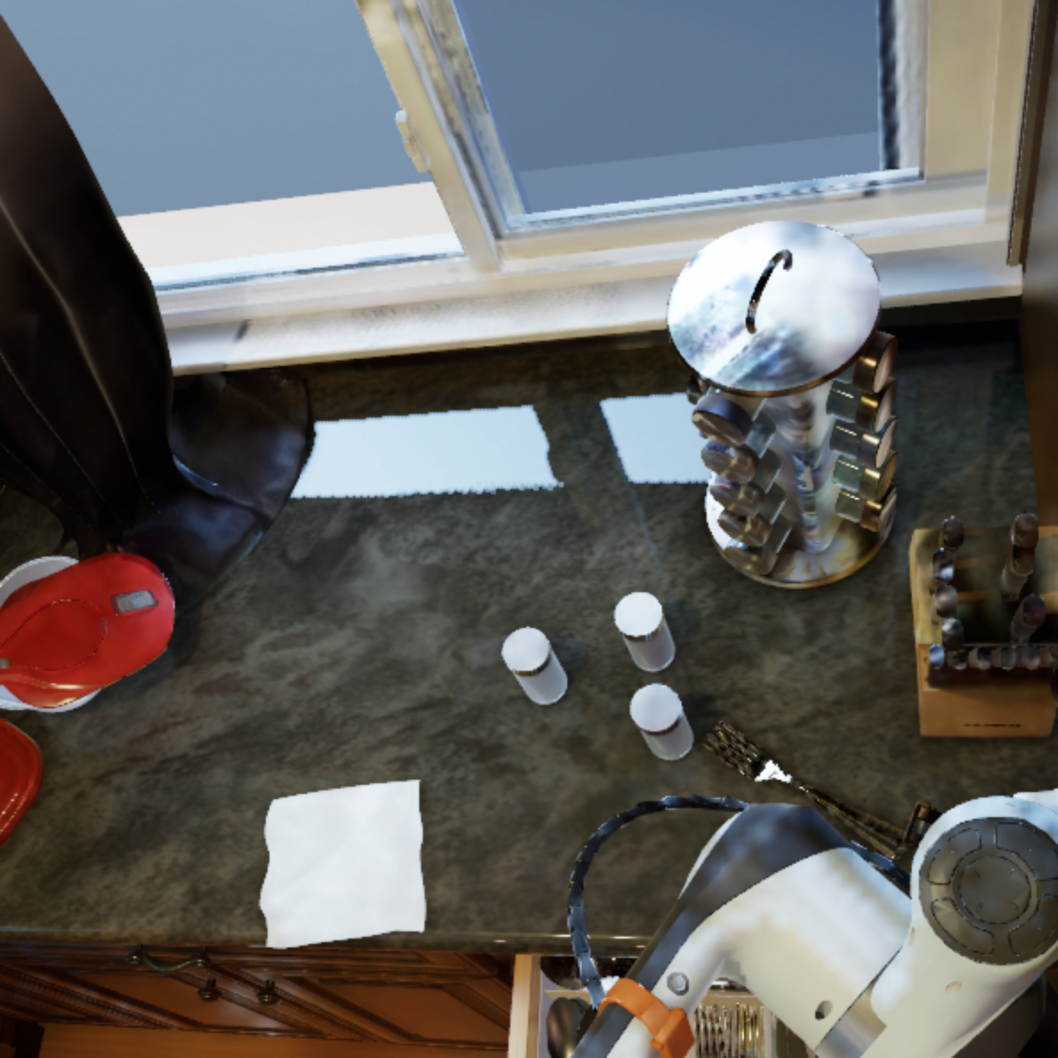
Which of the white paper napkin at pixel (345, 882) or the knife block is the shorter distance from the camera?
the knife block
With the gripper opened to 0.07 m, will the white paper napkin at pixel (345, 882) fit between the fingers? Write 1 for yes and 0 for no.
0
